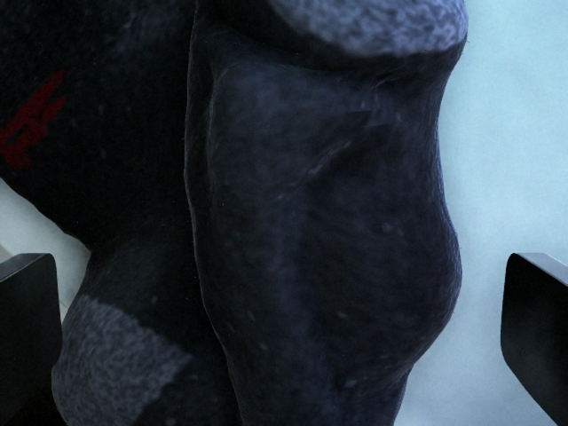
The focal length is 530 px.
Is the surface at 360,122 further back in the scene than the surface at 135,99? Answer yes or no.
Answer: no
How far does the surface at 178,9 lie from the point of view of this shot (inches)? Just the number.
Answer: 4.6
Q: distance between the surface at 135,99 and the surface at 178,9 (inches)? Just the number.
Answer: 0.9
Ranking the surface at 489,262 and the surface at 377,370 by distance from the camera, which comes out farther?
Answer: surface at 489,262
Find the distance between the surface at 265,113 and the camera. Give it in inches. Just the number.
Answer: 3.1
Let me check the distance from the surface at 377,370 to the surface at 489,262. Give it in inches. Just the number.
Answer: 2.3
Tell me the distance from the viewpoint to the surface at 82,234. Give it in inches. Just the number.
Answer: 5.4
